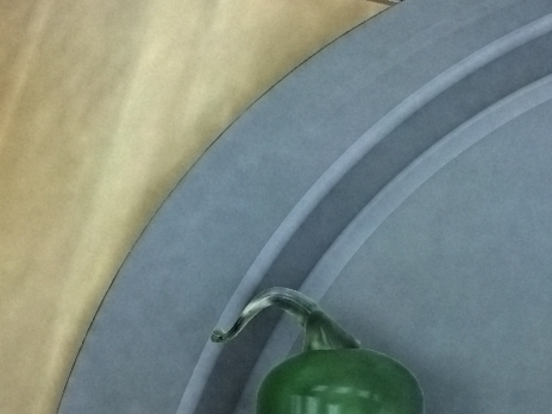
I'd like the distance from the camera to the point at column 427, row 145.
Around 9.6 inches
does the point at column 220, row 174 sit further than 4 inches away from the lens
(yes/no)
Yes
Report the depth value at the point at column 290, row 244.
Around 9.1 inches
